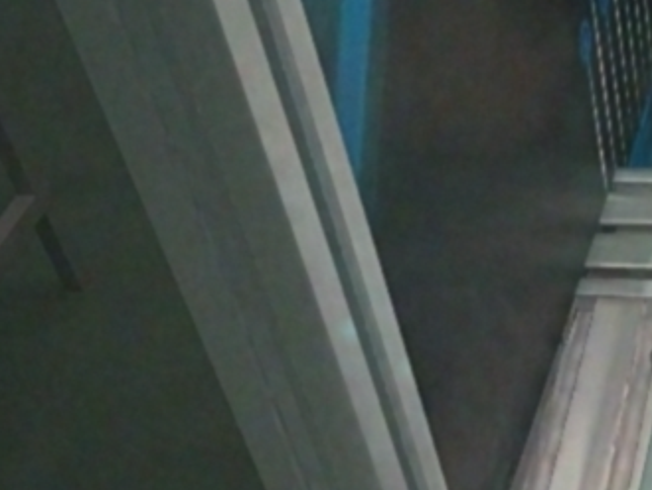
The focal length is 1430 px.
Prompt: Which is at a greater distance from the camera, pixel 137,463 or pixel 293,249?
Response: Pixel 137,463

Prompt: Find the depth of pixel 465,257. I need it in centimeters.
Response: 47.1 centimeters

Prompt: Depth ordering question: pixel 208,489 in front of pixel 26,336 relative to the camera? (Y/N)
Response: Y

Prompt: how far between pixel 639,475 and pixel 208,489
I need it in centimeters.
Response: 117.3 centimeters

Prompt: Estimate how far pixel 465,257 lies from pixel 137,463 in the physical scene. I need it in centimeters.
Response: 129.5 centimeters

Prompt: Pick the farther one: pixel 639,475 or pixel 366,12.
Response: Pixel 639,475

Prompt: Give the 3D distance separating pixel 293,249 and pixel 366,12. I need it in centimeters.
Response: 13.8 centimeters

